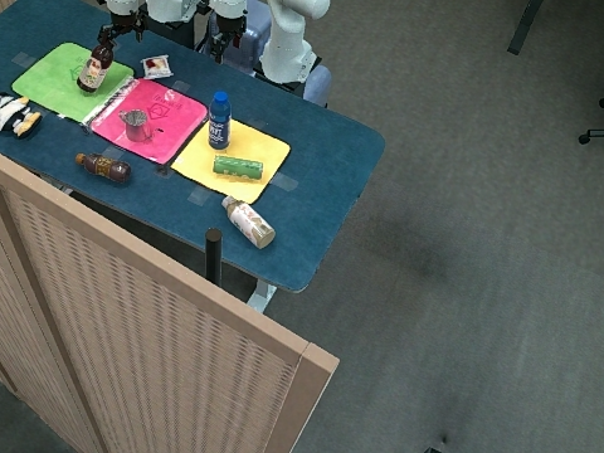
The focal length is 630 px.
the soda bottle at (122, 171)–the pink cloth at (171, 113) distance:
1.1 ft
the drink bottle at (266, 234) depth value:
5.9 ft
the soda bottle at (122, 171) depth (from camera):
6.1 ft
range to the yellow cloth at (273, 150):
6.7 ft
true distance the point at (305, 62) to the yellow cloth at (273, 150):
1.4 ft
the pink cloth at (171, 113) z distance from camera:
6.8 ft
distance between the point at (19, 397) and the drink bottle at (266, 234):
3.5 ft
